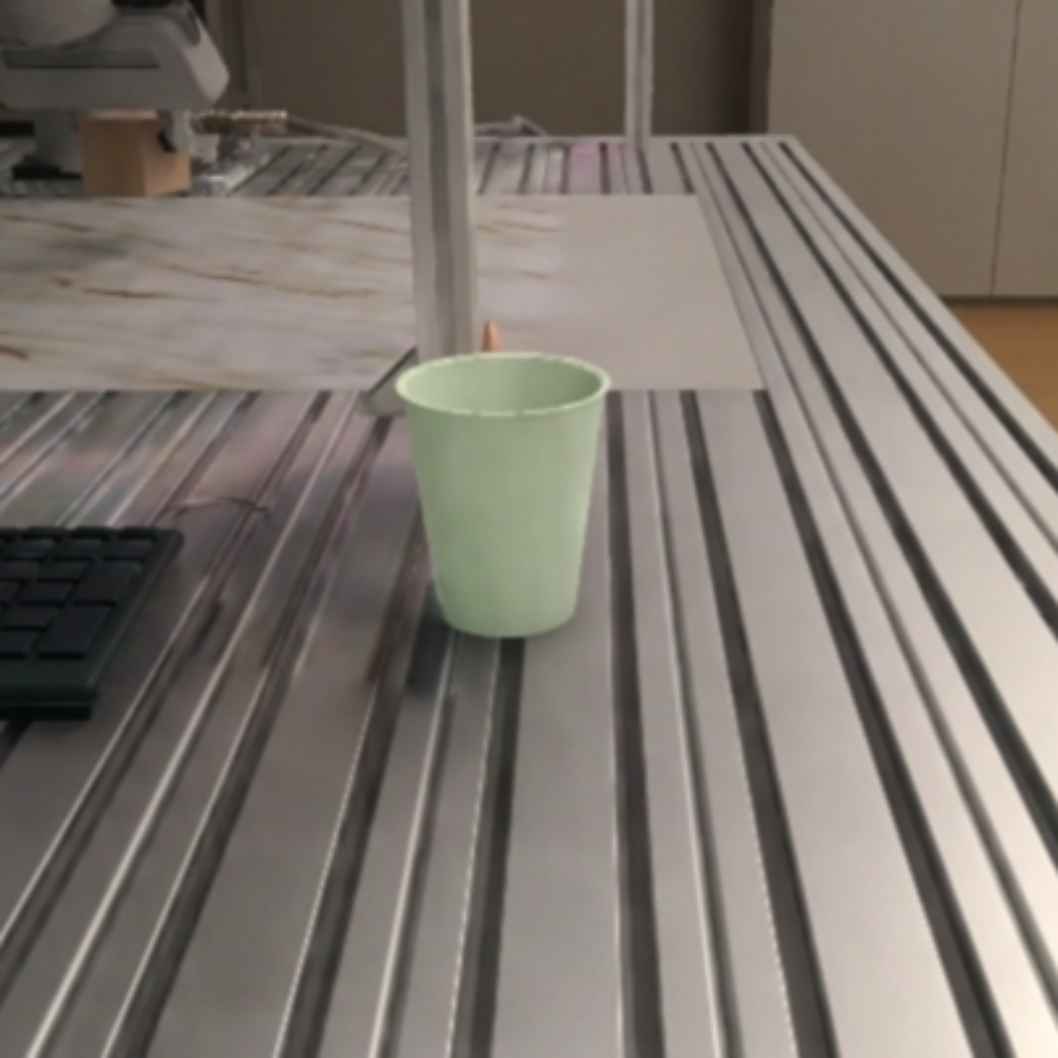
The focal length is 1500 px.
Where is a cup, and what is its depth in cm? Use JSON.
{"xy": [493, 511], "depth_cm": 52.6}
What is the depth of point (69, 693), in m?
0.485
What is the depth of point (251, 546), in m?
0.631
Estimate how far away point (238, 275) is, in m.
1.107
